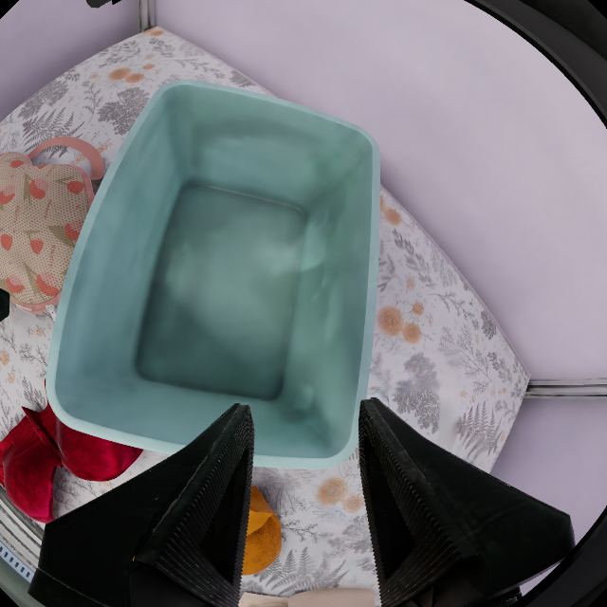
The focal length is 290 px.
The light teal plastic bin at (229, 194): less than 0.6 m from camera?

Yes

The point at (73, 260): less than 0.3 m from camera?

Yes

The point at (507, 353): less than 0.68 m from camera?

Yes

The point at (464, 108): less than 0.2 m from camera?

No

